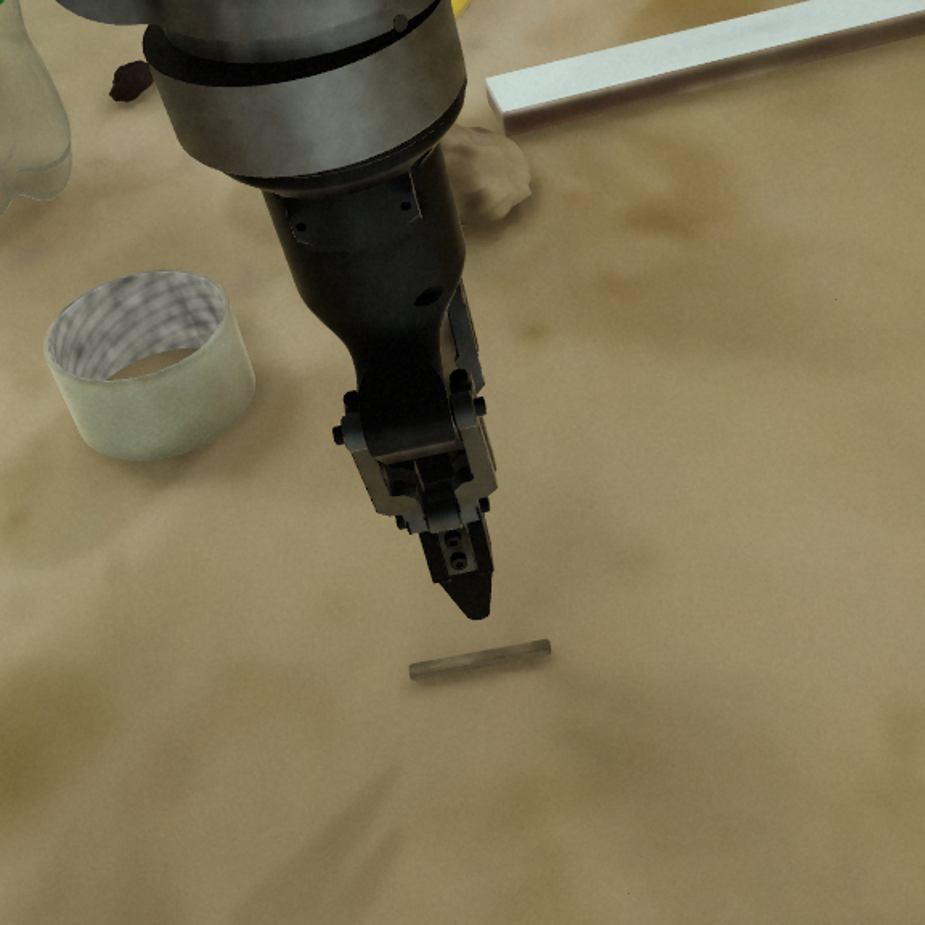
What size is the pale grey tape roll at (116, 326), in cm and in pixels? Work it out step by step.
Physical size: about 7.9 cm
Edge pixels: (64, 400), (238, 330)
Size in the image = sqrt((238 - 64)^2 + (400 - 330)^2) = 188 px
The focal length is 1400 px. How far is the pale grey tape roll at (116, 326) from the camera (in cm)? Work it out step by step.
Distance from the camera = focal length * physical size / size in the image = 1400 * 7.9 / 188 = 58.8 cm
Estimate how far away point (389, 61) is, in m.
0.32
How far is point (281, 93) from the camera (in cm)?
31.4
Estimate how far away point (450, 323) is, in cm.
44.0
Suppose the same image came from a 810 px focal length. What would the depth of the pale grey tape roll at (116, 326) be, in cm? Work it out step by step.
Distance from the camera = focal length * physical size / size in the image = 810 * 7.9 / 188 = 34.0 cm
